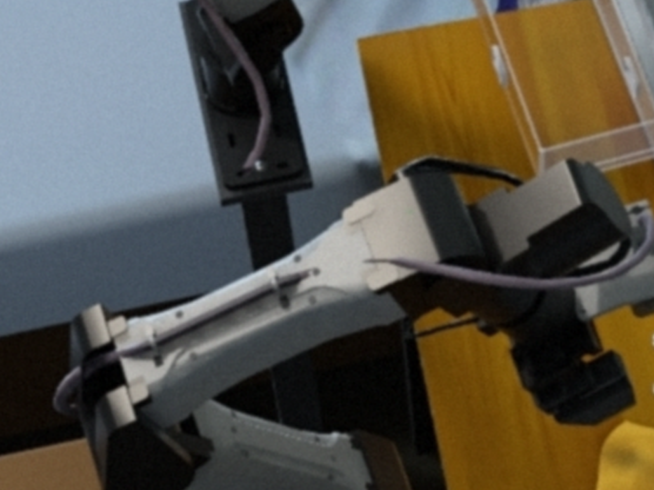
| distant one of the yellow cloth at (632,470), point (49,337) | point (49,337) |
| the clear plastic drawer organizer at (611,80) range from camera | 231 cm |
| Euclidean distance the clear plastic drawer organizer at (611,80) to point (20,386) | 94 cm |
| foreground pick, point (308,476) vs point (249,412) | point (308,476) |
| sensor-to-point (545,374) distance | 191 cm |
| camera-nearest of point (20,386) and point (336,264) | point (336,264) |
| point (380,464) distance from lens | 206 cm |
